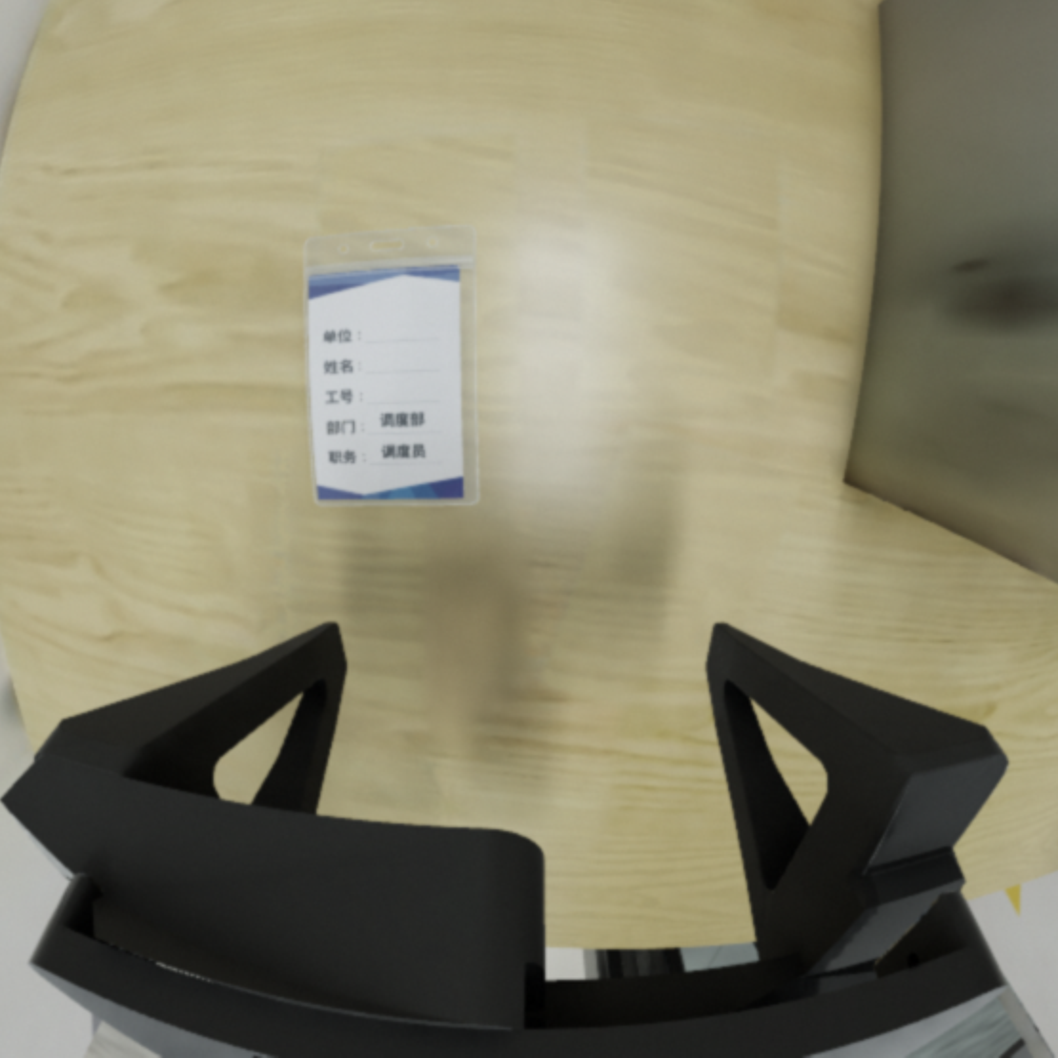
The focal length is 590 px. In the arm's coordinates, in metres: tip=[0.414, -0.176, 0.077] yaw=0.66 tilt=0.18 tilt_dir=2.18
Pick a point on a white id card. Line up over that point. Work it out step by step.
White id card: at (370, 408)
Going straight down, the gripper lands at: (528, 515)
Gap right in the picture: about -0.067 m
Gap up in the picture: about 0.047 m
Picture right, in the arm's axes = (cos(yaw), sin(yaw)) = (cos(0.66), sin(0.66)) = (0.790, 0.613)
Picture up, in the arm's axes = (-sin(yaw), cos(yaw)) = (-0.613, 0.790)
Move = gap right * picture right + gap up * picture up = -0.067 * (0.790, 0.613) + 0.047 * (-0.613, 0.790) = (-0.082, -0.004) m
Target = tip + move = (0.414, -0.176) + (-0.082, -0.004) = (0.332, -0.180) m
Length of the move = sqrt((-0.082)^2 + (-0.004)^2) = 0.082 m
Lined up already (within 0.02 m)? 0.082 >= 0.02, so no
